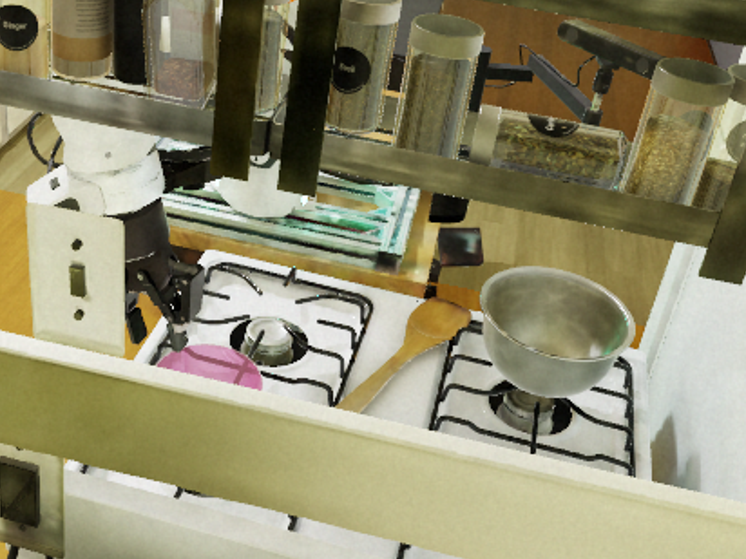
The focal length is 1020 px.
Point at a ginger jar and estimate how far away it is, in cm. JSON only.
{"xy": [31, 42], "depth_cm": 67.4}
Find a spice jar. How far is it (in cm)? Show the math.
Position in the image: (679, 158)
Edges: (657, 198), (698, 61)
Size in pixels = √((698 − 657)² + (198 − 61)²) = 143 px
True size ≈ 8.4 cm
Distance = focal length × true size / size in pixels = 1020 × 8.4 / 143 = 59.9 cm
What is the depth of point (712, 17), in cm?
55.1
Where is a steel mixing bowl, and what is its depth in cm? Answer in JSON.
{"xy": [567, 321], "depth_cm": 126.0}
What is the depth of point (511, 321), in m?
1.264
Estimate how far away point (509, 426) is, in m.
1.235
